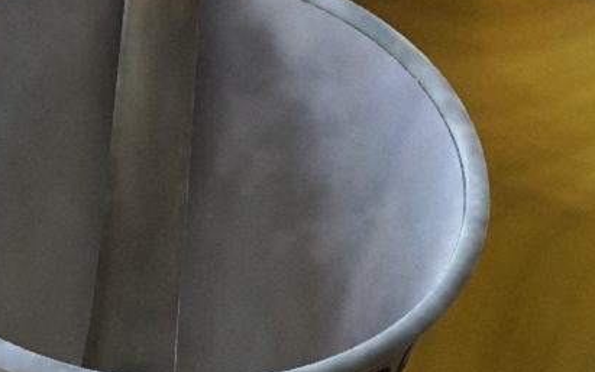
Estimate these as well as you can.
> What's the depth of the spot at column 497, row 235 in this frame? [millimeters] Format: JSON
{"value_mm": 384}
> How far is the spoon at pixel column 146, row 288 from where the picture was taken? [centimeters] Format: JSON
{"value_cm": 25.9}
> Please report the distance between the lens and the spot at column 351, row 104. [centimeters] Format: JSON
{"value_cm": 25.6}
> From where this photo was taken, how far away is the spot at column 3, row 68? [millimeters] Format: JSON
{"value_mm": 253}
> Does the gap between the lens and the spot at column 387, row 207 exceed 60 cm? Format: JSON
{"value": false}
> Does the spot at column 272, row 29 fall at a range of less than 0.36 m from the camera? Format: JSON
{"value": true}
